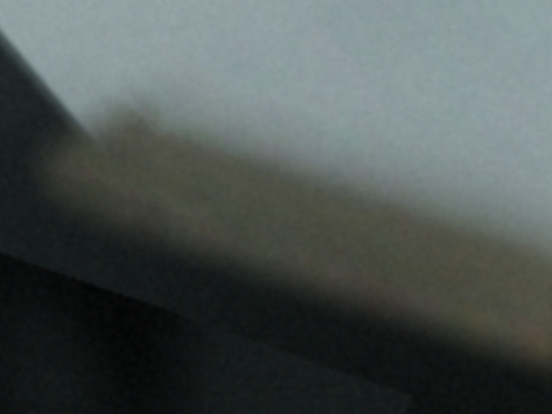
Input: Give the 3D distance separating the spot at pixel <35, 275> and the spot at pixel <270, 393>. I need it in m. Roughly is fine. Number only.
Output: 0.2
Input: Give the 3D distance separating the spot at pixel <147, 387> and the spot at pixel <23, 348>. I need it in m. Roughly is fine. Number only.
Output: 0.1
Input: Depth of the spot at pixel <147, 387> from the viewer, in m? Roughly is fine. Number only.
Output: 3.1
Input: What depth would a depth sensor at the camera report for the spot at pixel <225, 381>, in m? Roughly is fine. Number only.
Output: 3.1
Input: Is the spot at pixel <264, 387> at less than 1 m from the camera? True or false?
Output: false
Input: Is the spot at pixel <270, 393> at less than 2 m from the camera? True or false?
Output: false
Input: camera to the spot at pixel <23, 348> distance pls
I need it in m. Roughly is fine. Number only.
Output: 3.1
